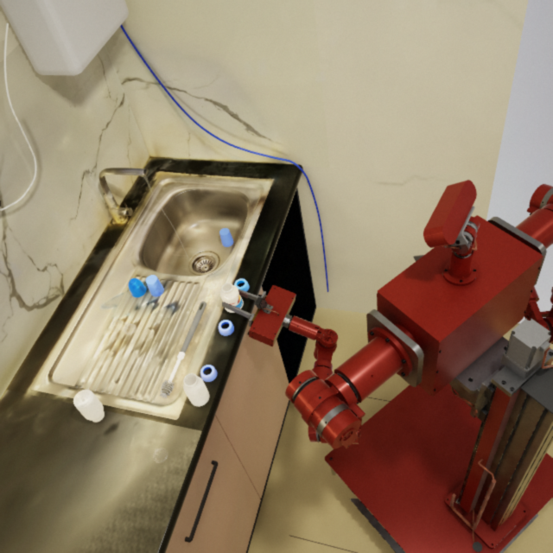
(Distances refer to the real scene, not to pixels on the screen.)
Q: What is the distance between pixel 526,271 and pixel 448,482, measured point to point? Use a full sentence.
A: As the crow flies, pixel 526,271 to pixel 448,482 is 0.97 m.
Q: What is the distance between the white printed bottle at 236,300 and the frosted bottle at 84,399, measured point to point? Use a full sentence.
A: As the crow flies, the white printed bottle at 236,300 to the frosted bottle at 84,399 is 0.48 m.
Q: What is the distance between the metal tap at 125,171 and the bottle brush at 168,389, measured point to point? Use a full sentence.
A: As the crow flies, the metal tap at 125,171 to the bottle brush at 168,389 is 0.71 m.
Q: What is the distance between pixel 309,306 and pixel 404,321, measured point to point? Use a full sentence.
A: As the crow flies, pixel 309,306 to pixel 404,321 is 1.54 m.
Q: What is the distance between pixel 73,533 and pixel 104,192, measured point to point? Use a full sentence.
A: As the crow flies, pixel 73,533 to pixel 104,192 is 1.04 m.
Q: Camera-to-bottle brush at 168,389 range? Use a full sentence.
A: The bottle brush at 168,389 lies at roughly 1.49 m from the camera.
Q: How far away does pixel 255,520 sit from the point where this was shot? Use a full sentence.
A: Pixel 255,520 is at a depth of 2.08 m.
